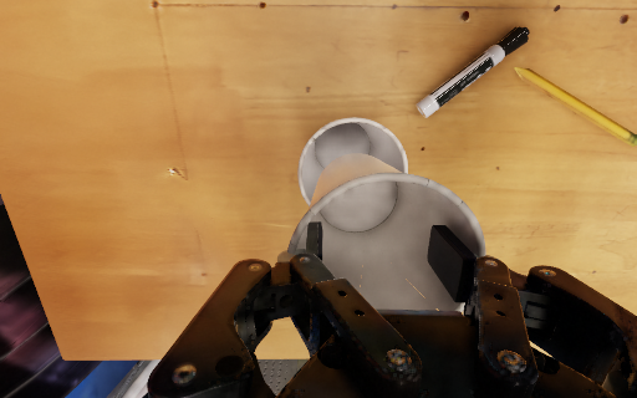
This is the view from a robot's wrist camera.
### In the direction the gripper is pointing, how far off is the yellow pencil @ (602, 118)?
19.8 centimeters

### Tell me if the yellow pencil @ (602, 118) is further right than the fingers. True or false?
True

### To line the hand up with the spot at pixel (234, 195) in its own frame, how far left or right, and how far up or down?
Left 12.7 centimeters / down 4.8 centimeters

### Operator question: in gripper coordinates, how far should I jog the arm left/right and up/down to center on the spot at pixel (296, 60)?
Left 5.0 centimeters / up 9.9 centimeters

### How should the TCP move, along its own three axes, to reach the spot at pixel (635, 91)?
Right 31.0 centimeters / up 6.9 centimeters / forward 20.1 centimeters

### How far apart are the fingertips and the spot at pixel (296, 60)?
22.8 centimeters

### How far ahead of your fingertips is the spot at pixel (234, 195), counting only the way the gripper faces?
20.2 centimeters

